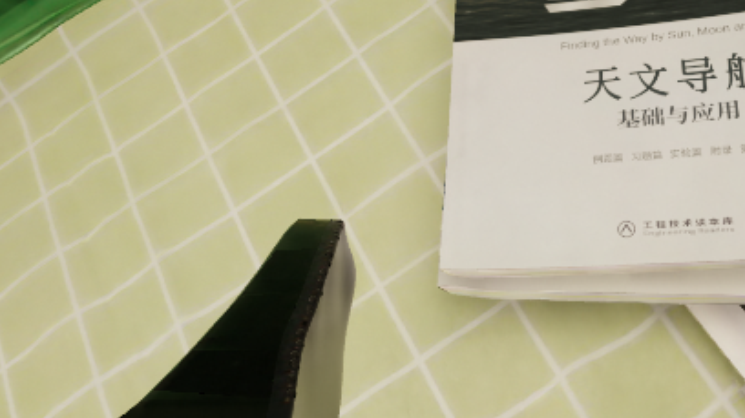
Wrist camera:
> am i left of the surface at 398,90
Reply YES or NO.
NO
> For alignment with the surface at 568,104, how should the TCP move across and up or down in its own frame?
1.2 in to the right, 3.3 in down
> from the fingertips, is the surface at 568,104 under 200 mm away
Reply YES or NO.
NO
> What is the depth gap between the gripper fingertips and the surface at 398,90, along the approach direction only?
about 11.9 in
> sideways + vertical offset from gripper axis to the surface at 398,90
1.6 in to the left, 4.3 in down
